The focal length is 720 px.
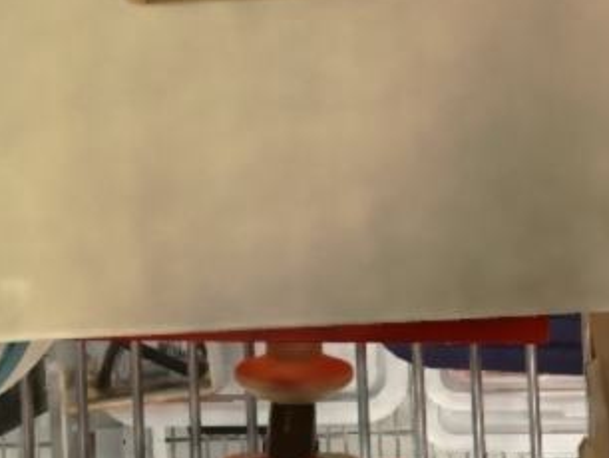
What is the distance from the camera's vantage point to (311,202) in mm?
146

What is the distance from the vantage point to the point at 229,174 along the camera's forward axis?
14.7 cm

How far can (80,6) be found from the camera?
0.489 feet

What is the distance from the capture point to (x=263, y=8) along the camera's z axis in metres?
0.148

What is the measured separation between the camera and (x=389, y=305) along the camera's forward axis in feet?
0.475

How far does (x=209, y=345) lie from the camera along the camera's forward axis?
0.611 meters

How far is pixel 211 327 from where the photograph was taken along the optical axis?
0.479 feet

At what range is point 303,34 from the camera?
0.147m

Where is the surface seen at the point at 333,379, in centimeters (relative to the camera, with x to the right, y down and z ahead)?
(0.8, 3.9, 18.8)

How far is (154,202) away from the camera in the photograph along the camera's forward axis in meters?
0.147

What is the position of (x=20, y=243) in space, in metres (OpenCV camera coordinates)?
(-0.058, 0.003, 0.148)

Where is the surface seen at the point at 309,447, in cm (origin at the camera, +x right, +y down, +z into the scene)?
(0.1, 5.4, 17.8)
